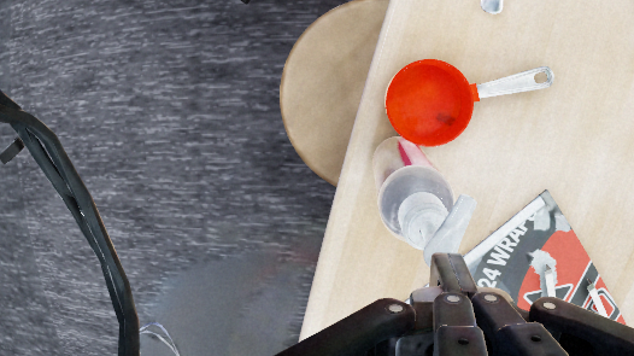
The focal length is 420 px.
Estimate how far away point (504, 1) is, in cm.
33.4
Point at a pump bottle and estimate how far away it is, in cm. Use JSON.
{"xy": [429, 221], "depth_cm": 21.4}
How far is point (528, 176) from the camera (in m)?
0.392
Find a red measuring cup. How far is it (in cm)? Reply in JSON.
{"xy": [426, 86], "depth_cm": 35.7}
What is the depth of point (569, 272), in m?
0.426
